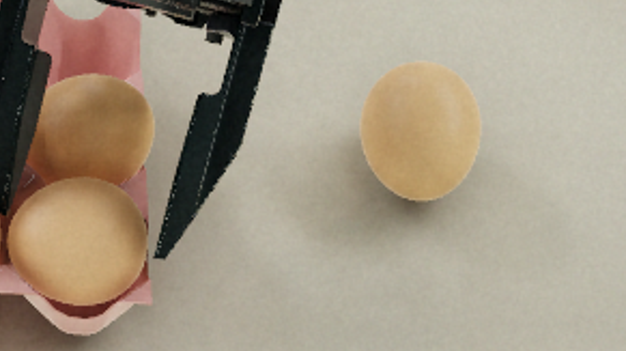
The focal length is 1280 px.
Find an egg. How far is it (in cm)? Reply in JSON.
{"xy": [108, 235], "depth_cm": 39.5}
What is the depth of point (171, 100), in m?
0.504
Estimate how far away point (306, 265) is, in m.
0.459
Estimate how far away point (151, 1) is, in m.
0.408
